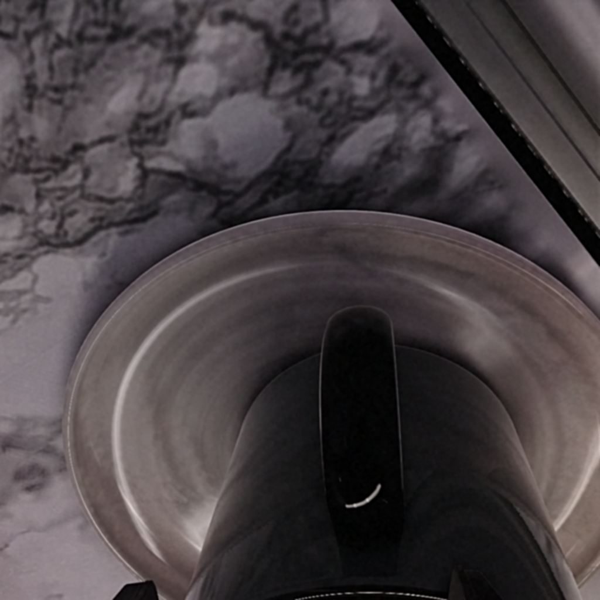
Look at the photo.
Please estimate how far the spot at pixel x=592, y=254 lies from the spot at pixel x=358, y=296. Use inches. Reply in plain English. Going straight from the spot at pixel x=592, y=254 to the spot at pixel x=358, y=296 covers 5.6 in.
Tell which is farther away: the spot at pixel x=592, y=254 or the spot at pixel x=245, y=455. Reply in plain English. When the spot at pixel x=592, y=254 and the spot at pixel x=245, y=455 are compared by camera distance, the farther is the spot at pixel x=592, y=254.
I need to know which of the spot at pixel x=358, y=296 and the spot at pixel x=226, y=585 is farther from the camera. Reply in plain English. Between the spot at pixel x=226, y=585 and the spot at pixel x=358, y=296, the one that lies farther from the camera is the spot at pixel x=358, y=296.
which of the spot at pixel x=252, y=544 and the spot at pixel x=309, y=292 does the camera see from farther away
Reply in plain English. Comparing how far the spot at pixel x=252, y=544 and the spot at pixel x=309, y=292 are from the camera, the farther is the spot at pixel x=309, y=292.
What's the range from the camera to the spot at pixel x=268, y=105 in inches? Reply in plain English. The distance between the camera and the spot at pixel x=268, y=105 comes out to 6.6 in.
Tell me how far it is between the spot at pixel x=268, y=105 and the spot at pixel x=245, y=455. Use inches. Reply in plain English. distance from the spot at pixel x=268, y=105 to the spot at pixel x=245, y=455 is roughly 3.7 in
